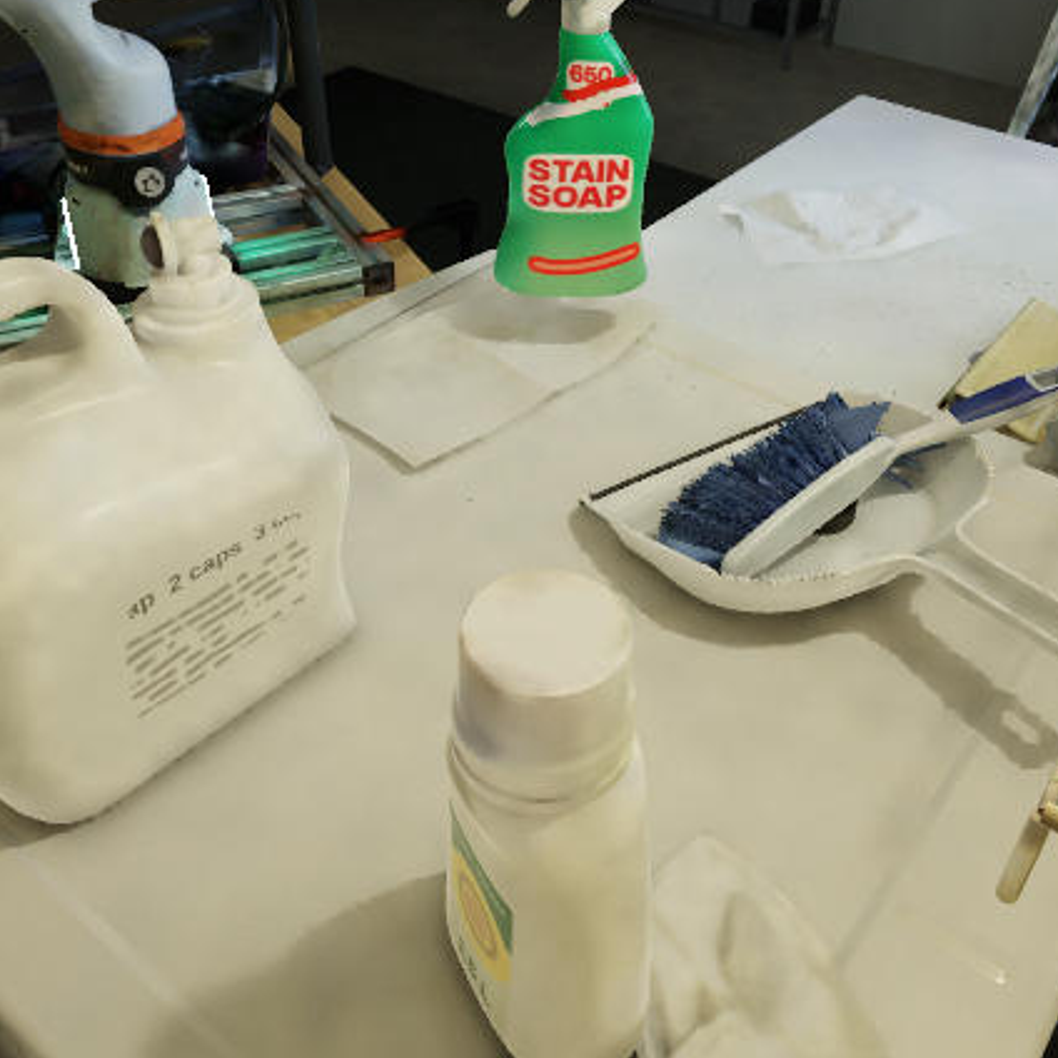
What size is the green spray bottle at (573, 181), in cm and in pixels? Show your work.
Actual size ≈ 19.5 cm
Opposite edges: (570, 296), (579, 35)
Size in the image = √((579 - 570)² + (296 - 35)²) = 261 px
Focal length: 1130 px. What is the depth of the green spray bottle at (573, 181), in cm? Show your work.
Depth = focal length · actual size / size in the image = 1130 · 19.5 / 261 = 84.4 cm
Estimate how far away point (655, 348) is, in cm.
94.2
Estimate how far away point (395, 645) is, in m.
0.672
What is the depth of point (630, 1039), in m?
0.468
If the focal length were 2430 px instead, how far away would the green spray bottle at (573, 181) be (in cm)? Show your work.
Depth = focal length · actual size / size in the image = 2430 · 19.5 / 261 = 181.6 cm
